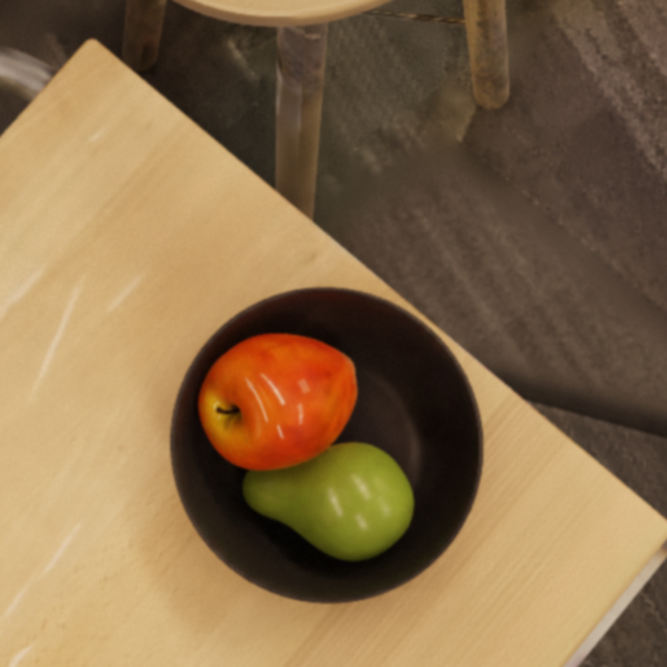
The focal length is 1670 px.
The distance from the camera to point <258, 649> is 95.4 centimetres.
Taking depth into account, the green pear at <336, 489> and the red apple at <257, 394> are 6.8 centimetres apart.
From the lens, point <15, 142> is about 99.1 centimetres away.
